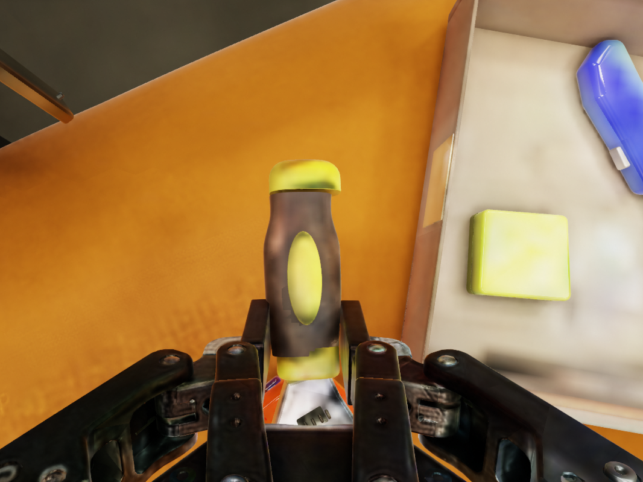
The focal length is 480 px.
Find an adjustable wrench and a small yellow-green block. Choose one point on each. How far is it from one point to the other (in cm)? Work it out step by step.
Adjustable wrench: at (306, 209), depth: about 17.4 cm
Small yellow-green block: at (537, 254), depth: about 28.4 cm
Difference across the image: about 14.0 cm
Depth difference = 28.4 - 17.4 = 11.0 cm
Total distance = sqrt(difference across the image^2 + depth difference^2) = sqrt(14.0^2 + 11.0^2) = 17.8 cm
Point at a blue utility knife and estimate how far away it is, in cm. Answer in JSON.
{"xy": [631, 122], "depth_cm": 29.7}
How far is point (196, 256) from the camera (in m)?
0.308
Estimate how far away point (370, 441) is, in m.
0.095
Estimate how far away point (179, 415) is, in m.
0.132
